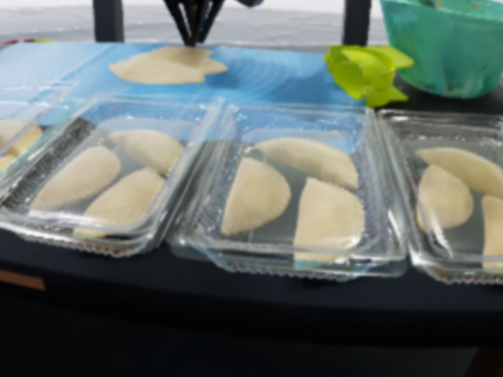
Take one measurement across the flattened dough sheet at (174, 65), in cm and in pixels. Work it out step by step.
Real span ≈ 14.0 cm
Edge pixels: (109, 65), (224, 65)
Apparent span = 224 - 109 = 115 px
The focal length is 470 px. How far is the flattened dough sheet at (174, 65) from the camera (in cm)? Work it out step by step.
Distance = focal length * real span / apparent span = 470 * 14.0 / 115 = 57.2 cm
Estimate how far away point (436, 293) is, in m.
0.228
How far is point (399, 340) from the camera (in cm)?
22.7
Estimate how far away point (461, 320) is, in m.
0.216
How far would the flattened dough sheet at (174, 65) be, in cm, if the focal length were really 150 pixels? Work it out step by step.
Distance = focal length * real span / apparent span = 150 * 14.0 / 115 = 18.3 cm
